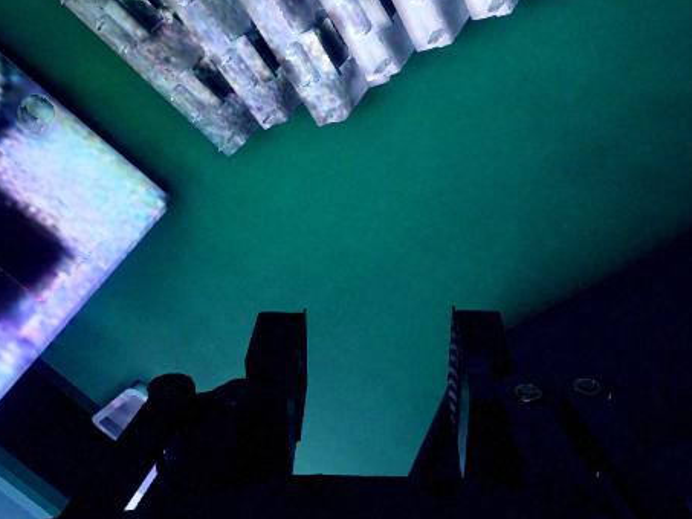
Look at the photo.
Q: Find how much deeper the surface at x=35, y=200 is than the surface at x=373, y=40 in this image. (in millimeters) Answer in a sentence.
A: It's 80 millimetres farther away.
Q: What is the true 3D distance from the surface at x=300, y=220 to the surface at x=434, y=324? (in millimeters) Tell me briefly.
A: ~78 millimetres
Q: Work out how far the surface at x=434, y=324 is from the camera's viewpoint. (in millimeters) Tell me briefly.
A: Looks like 431 millimetres.
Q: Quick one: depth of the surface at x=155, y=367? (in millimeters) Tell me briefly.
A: Close to 546 millimetres.
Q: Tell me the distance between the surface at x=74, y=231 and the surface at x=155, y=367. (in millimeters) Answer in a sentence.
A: The distance is about 165 millimetres.
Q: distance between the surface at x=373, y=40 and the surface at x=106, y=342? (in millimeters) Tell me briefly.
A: Looks like 303 millimetres.
